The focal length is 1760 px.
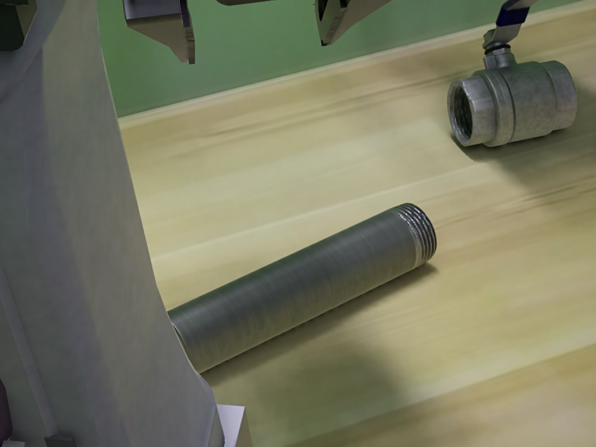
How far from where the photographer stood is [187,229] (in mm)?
922

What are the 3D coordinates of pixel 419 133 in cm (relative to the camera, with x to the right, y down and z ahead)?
(6.9, -5.1, 99.9)

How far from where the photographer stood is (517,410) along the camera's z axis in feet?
2.545

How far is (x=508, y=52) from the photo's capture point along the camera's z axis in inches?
38.54

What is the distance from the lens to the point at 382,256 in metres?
0.846

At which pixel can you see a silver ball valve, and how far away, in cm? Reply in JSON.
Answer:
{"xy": [532, 101], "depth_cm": 95.9}

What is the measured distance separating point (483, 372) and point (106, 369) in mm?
434

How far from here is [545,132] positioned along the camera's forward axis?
97.5 cm

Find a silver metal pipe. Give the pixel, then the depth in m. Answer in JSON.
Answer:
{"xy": [380, 249], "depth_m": 0.846}

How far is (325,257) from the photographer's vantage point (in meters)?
0.833

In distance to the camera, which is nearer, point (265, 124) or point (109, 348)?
point (109, 348)

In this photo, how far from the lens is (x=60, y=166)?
1.137ft

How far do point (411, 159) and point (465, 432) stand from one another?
0.245 metres

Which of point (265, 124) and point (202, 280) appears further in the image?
point (265, 124)

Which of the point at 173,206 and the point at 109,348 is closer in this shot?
the point at 109,348

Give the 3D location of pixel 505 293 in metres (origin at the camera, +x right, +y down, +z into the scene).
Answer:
(0.101, 0.034, 0.855)

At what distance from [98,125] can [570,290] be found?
0.519 m

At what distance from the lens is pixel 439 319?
0.839 meters

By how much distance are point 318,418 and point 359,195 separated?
0.640 feet
